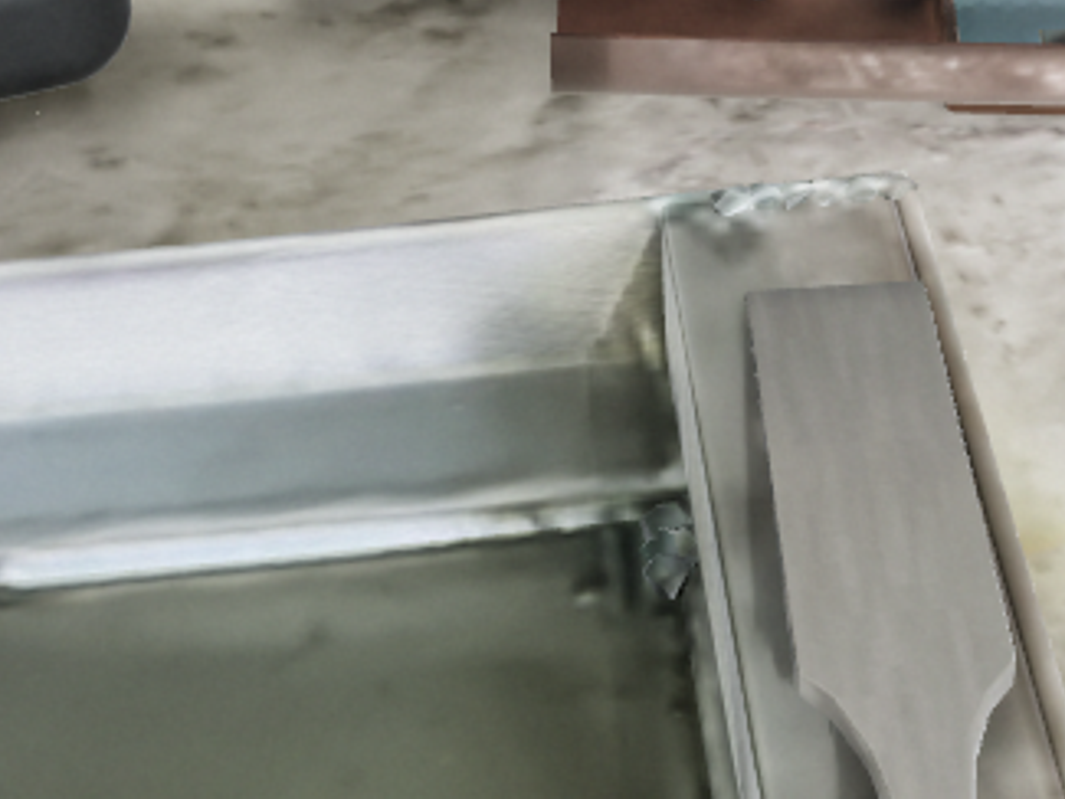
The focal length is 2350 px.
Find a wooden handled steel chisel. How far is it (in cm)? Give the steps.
Position in the image: (942, 659)
Edges: (780, 555), (986, 528)
Span in pixels = sqrt((986 - 780)^2 + (555 - 528)^2) = 208 px
Real span ≈ 3.7 cm
Depth = focal length * real span / span in pixels = 2350 * 3.7 / 208 = 41.8 cm
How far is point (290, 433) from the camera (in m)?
0.521
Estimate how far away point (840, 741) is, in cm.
39.8
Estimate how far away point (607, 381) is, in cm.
52.4
